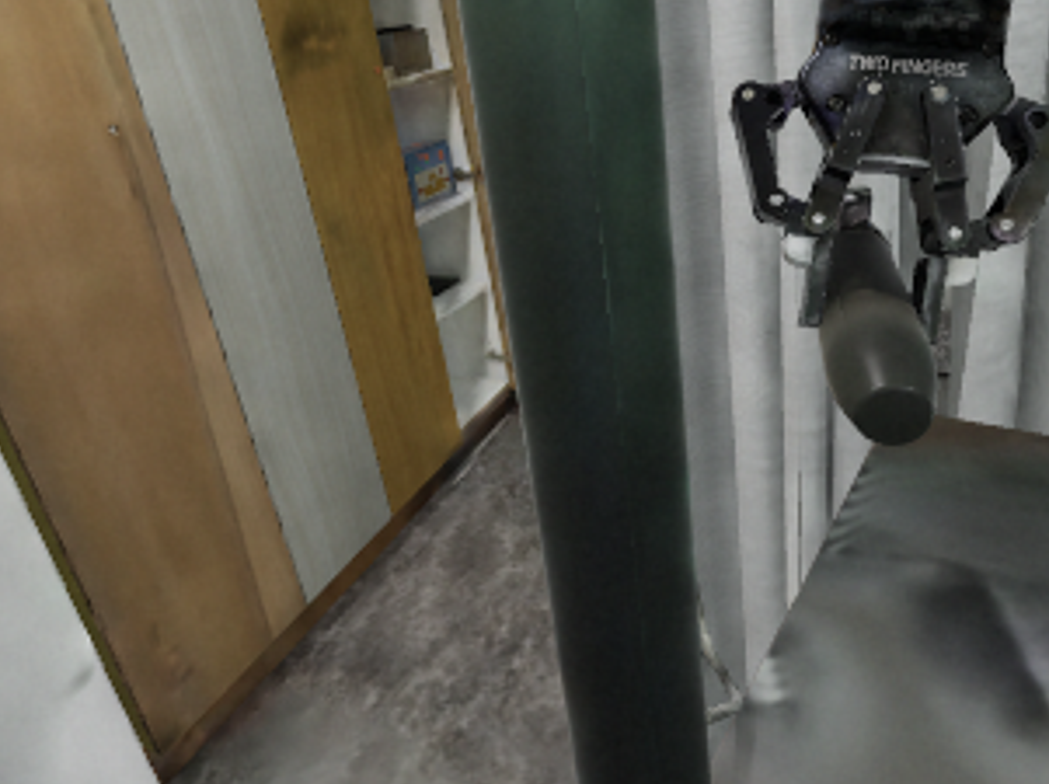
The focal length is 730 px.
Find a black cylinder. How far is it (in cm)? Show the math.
Pixel: (873, 329)
Endpoints: (819, 339), (912, 303)
Size in the image = sqrt((912 - 819)**2 + (339 - 303)**2) = 100 px
Real size ~ 3.9 cm
Depth = focal length * real size / size in the image = 730 * 3.9 / 100 = 28.5 cm
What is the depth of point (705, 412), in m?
0.843
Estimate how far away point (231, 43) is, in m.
1.346
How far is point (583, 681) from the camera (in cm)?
12.7
